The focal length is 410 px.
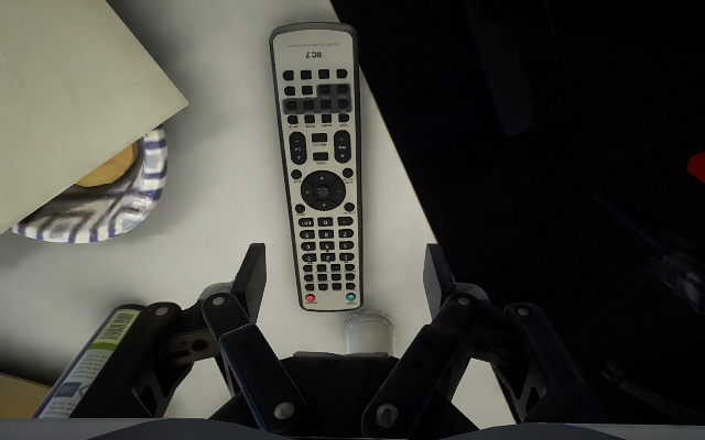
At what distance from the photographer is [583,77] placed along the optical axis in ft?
3.226

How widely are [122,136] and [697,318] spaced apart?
1.738 m

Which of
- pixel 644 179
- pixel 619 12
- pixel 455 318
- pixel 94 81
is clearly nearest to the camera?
pixel 455 318

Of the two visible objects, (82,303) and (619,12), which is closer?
(82,303)

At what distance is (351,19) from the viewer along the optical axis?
91.8 centimetres

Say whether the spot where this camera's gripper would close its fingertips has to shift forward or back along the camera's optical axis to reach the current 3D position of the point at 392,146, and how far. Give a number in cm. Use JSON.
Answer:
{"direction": "forward", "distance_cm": 8.4}

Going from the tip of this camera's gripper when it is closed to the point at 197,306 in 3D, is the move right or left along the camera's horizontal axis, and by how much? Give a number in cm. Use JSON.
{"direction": "left", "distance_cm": 5.3}

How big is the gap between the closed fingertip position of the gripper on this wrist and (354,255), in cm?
10.2

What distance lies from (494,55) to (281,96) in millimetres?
777

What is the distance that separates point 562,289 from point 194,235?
1.271 meters

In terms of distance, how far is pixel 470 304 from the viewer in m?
0.142

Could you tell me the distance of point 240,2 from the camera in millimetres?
239

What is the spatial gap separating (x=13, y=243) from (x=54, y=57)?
0.180 m

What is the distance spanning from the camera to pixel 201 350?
14.6 cm

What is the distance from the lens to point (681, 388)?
1.527 meters

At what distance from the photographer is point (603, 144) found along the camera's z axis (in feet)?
3.494

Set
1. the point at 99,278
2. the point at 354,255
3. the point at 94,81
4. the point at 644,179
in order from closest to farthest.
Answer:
the point at 94,81 < the point at 354,255 < the point at 99,278 < the point at 644,179

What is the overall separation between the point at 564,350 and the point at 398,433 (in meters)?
0.061

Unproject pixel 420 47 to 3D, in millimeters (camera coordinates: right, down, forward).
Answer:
(156, -398, 948)

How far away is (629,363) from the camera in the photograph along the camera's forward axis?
1.459 meters

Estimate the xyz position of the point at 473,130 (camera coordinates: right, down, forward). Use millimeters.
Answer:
(306, -228, 1044)

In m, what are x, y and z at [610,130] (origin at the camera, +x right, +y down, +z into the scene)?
(0.658, -0.229, 1.047)

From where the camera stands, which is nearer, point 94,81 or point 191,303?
point 94,81

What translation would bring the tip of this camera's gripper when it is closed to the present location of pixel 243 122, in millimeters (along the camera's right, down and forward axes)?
(-68, -78, 75)

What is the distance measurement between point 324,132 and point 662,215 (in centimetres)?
128.2

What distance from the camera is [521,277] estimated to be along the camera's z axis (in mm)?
1271

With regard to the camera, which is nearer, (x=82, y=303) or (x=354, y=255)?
(x=354, y=255)
